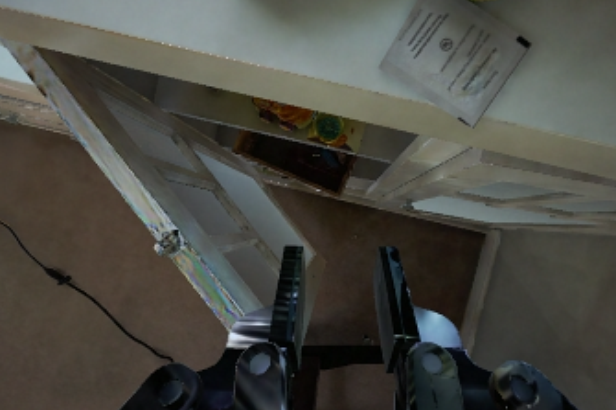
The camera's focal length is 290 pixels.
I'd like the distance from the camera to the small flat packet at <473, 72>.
That's 183 mm.
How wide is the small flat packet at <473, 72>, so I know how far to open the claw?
Approximately 75 mm.
